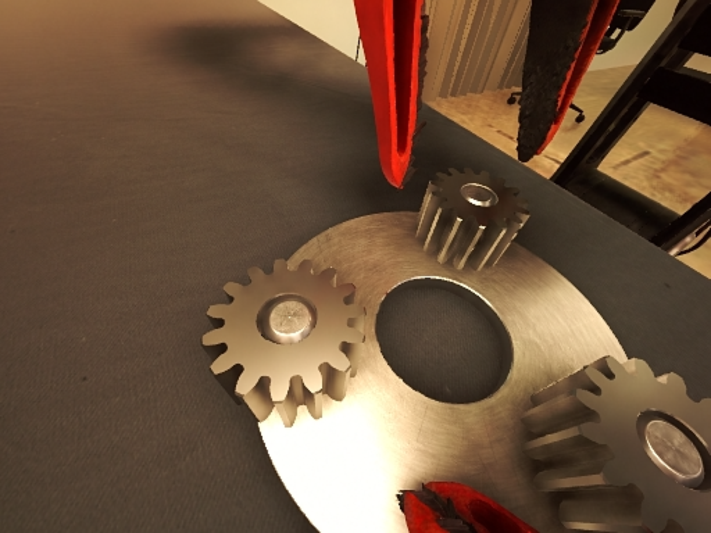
In camera coordinates, the silver gear seen at (443,225) has a depth of 0.120 m.
Straight-line distance, point (532,482) to the silver gear seen at (443,225): 0.087 m.
Point (402,321) sits 0.117 m from the camera.
Seen from the camera, point (4,410) lies at a depth of 0.086 m.
Point (15,81) sits 0.226 m from the camera.
